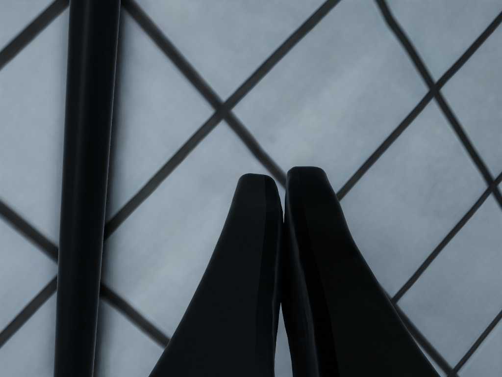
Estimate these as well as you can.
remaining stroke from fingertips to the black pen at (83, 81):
0.023 m.
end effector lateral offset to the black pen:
0.036 m left.
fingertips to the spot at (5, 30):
0.062 m.
